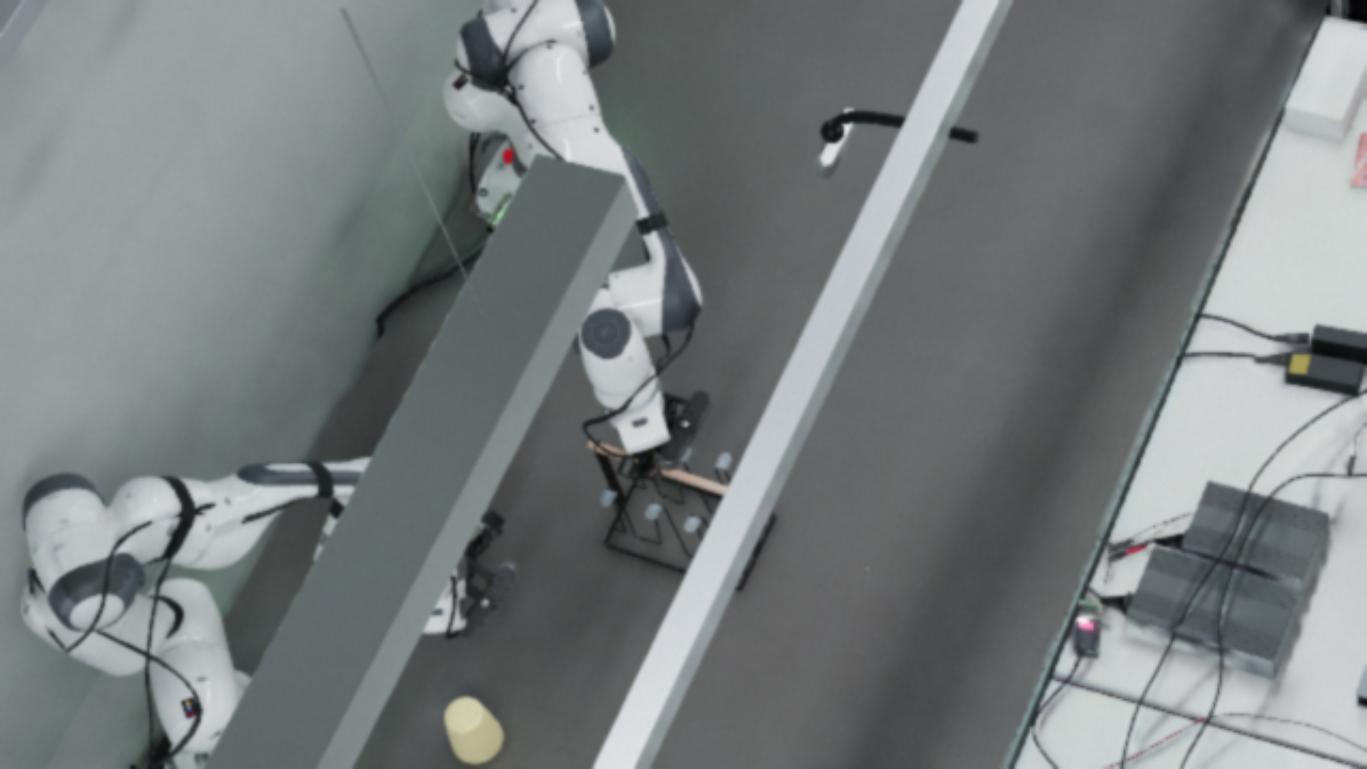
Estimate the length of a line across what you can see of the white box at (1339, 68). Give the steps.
True size ~ 18.4 cm
Edge pixels: (1309, 136), (1357, 28)
Size in the image = sqrt((1357 - 1309)**2 + (136 - 28)**2) = 118 px
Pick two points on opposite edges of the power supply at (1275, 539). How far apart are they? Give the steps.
True size ~ 11.8 cm
Edge pixels: (1239, 525), (1319, 557)
Size in the image = sqrt((1319 - 1239)**2 + (557 - 525)**2) = 86 px
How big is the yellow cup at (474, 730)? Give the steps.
True size ~ 10.0 cm
Edge pixels: (463, 697), (484, 761)
Size in the image = sqrt((484 - 463)**2 + (761 - 697)**2) = 67 px
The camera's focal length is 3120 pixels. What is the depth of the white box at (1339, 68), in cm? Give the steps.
Depth = focal length * true size / size in the image = 3120 * 18.4 / 118 = 486.5 cm
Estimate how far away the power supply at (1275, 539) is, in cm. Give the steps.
Depth = focal length * true size / size in the image = 3120 * 11.8 / 86 = 428.1 cm
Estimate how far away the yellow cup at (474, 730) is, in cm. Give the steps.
Depth = focal length * true size / size in the image = 3120 * 10.0 / 67 = 465.7 cm
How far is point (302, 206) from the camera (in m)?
4.592
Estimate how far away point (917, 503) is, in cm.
451.5
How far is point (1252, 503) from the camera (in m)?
4.346
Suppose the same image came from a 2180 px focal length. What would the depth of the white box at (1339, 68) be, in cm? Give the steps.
Depth = focal length * true size / size in the image = 2180 * 18.4 / 118 = 339.9 cm
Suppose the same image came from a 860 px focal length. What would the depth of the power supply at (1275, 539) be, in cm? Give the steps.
Depth = focal length * true size / size in the image = 860 * 11.8 / 86 = 118.0 cm
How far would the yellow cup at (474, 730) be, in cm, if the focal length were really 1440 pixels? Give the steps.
Depth = focal length * true size / size in the image = 1440 * 10.0 / 67 = 214.9 cm
